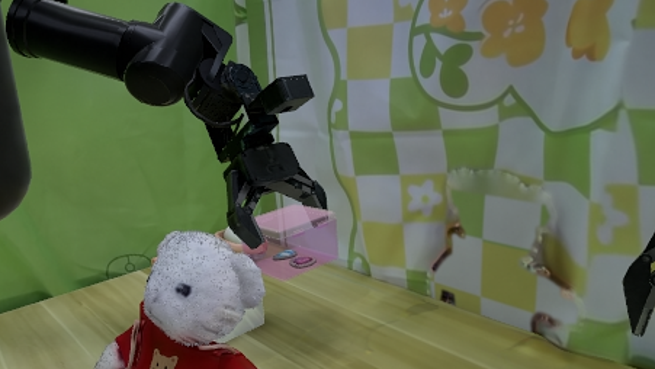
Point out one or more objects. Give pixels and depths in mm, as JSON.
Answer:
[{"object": "clear pink box", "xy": [302, 225], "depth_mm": 649}]

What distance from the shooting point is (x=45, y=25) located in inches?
26.03

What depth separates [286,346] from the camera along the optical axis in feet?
2.225

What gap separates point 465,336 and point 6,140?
22.91 inches

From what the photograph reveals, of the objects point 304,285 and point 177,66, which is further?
point 304,285

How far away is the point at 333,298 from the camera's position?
0.806 meters

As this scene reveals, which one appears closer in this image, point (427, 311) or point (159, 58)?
point (159, 58)

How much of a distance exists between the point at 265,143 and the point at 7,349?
0.447 m

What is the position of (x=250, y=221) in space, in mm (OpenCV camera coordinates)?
(-91, 44, 643)

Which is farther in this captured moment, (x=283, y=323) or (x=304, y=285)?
(x=304, y=285)

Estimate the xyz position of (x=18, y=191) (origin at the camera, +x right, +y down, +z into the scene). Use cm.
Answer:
(-13.6, 0.3, 23.4)

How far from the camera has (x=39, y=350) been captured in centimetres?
70.3

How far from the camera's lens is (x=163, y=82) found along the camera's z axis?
0.653 m

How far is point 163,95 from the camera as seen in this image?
0.668m

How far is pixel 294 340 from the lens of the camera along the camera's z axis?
27.21 inches

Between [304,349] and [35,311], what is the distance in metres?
0.456

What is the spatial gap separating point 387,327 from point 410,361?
0.084m

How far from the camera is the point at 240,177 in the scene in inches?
26.62
